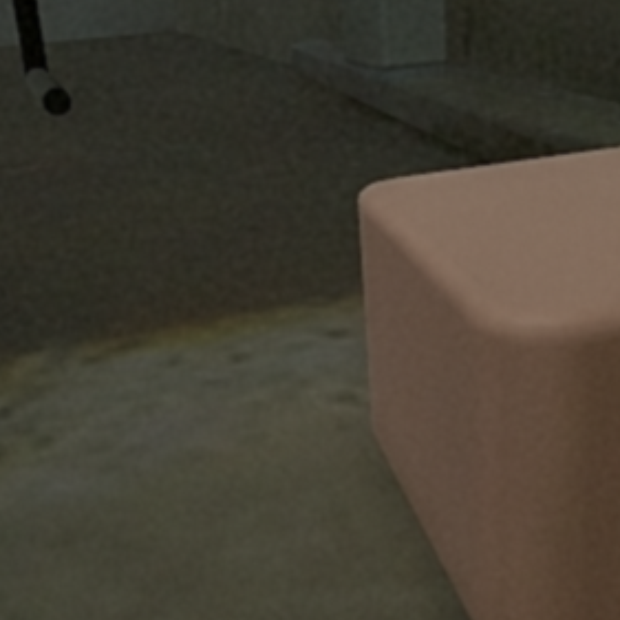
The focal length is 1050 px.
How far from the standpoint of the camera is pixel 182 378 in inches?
11.54

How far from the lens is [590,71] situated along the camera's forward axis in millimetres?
534

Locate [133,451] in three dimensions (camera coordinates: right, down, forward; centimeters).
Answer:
(-4.2, 3.4, 25.1)

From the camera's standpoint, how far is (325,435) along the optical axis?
9.88 inches

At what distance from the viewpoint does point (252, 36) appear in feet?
4.037

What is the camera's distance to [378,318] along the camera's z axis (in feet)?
0.722

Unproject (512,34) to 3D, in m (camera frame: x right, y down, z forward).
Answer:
(0.118, -0.159, 0.609)

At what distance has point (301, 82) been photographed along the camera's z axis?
93.4 cm

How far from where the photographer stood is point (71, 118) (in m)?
0.820

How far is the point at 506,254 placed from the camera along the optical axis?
0.563 ft

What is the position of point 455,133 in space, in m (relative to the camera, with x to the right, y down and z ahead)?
(0.075, -0.090, 0.540)

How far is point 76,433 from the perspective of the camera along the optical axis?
264 mm
